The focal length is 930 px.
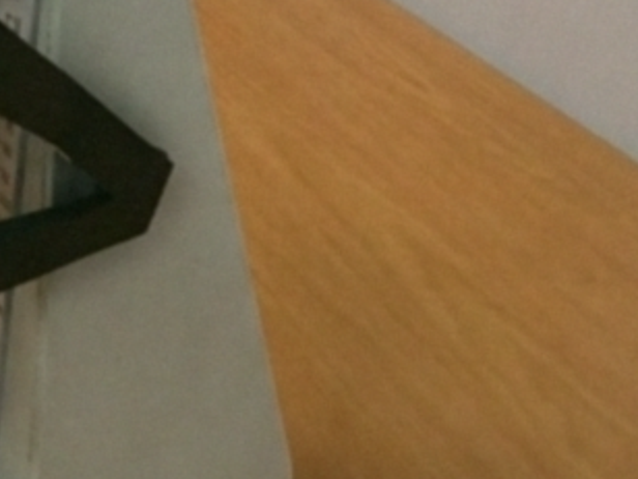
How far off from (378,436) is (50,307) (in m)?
0.217

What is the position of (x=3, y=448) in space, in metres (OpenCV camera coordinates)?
(-0.066, 0.044, 0.193)

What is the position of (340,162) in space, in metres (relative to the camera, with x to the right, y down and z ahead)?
(0.011, -0.043, 0.516)

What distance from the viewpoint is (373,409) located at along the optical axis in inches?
14.82

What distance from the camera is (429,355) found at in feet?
1.330

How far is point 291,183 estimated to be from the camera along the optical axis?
493mm

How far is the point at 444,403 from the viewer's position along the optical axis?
0.385 metres

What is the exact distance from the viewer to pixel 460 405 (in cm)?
38.6

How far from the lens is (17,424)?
0.611ft

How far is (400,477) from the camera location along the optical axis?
13.88 inches

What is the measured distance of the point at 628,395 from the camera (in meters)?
0.405

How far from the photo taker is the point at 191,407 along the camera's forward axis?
20.8 centimetres

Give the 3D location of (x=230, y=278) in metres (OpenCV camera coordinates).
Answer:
(-0.019, 0.008, 0.201)
